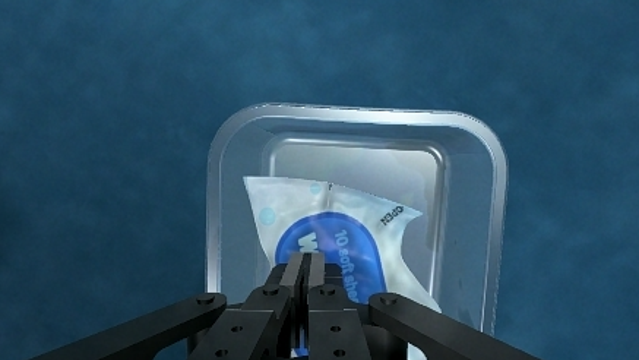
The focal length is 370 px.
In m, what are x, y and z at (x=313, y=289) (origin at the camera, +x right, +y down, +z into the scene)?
(-0.002, 0.034, 0.115)

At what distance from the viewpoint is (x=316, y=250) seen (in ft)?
0.520

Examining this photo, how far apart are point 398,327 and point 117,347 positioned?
6.7 cm

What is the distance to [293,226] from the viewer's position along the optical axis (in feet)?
0.534

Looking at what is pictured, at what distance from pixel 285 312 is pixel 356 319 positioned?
0.092ft

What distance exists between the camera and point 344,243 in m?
0.159

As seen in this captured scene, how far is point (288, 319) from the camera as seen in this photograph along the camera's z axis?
0.112 m

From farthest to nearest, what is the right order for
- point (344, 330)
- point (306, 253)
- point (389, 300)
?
point (306, 253), point (389, 300), point (344, 330)

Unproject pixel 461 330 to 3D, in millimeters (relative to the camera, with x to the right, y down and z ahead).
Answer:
(35, 37, 90)

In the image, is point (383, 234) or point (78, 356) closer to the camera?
point (78, 356)

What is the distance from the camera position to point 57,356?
83mm

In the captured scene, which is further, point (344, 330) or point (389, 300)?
point (389, 300)

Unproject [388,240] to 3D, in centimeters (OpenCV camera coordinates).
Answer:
(3.1, 2.8, 16.2)

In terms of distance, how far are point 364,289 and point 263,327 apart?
84mm

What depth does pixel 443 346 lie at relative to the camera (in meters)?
0.084

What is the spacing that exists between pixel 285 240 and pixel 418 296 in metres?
0.065

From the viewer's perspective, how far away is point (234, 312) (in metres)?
0.091

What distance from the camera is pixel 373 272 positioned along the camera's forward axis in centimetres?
15.9

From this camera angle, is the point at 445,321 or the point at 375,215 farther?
the point at 375,215

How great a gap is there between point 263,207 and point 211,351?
9.5cm

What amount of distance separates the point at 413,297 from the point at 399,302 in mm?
63

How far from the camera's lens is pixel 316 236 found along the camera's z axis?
0.523 ft

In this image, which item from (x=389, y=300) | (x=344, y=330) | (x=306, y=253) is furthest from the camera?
(x=306, y=253)
